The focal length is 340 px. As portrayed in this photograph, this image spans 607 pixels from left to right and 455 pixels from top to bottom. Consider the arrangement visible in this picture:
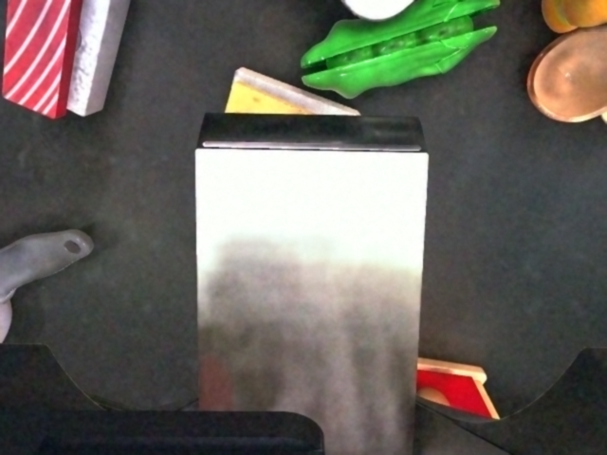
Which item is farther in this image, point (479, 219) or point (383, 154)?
point (479, 219)

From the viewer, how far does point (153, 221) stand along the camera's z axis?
237 mm

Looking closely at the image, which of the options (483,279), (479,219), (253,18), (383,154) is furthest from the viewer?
(483,279)

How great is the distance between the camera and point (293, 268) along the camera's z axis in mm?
109

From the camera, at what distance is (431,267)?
25.7 centimetres

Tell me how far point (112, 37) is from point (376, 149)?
6.02 inches

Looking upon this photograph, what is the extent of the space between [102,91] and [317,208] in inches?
6.17

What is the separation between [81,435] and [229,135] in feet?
0.300

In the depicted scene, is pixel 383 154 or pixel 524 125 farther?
pixel 524 125

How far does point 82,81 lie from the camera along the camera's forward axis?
17.3 cm

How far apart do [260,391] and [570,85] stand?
22.4cm

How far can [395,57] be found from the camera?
0.531ft

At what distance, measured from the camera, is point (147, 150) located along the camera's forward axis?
212 millimetres

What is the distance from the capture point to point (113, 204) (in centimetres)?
23.0

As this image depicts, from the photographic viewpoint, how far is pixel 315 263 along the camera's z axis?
10.9 cm

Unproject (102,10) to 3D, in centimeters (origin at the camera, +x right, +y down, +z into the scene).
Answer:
(-9.3, -10.0, 15.8)

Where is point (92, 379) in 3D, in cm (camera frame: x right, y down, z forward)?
(-19.6, 14.1, 31.8)
